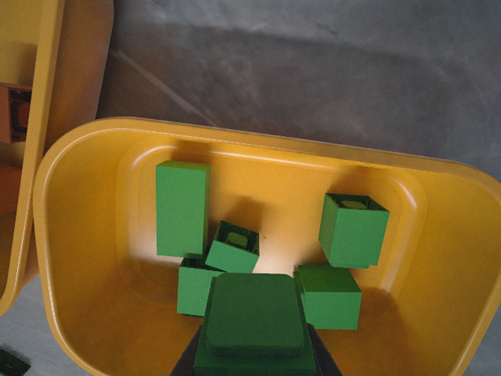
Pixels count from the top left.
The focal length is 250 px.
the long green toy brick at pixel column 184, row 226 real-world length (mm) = 66
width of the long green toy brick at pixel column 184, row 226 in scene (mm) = 35
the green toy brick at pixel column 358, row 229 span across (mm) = 43
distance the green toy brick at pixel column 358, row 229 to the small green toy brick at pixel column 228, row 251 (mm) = 84
